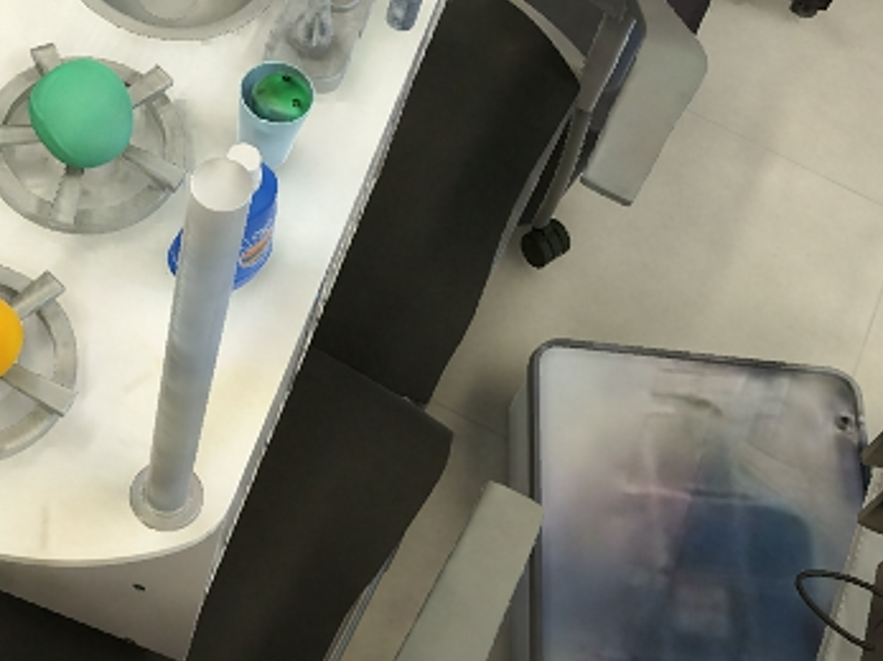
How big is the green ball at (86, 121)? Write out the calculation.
Real size ~ 6.7 cm
Opposite edges: (59, 66), (107, 162)
Size in the image = sqrt((107 - 59)**2 + (162 - 66)**2) = 107 px
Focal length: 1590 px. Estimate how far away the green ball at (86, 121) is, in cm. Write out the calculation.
Distance from the camera = focal length * real size / size in the image = 1590 * 6.7 / 107 = 99.6 cm
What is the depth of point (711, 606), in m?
1.761
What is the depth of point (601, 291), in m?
2.100
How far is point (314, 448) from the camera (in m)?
1.432
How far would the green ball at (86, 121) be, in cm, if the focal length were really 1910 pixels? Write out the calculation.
Distance from the camera = focal length * real size / size in the image = 1910 * 6.7 / 107 = 119.6 cm
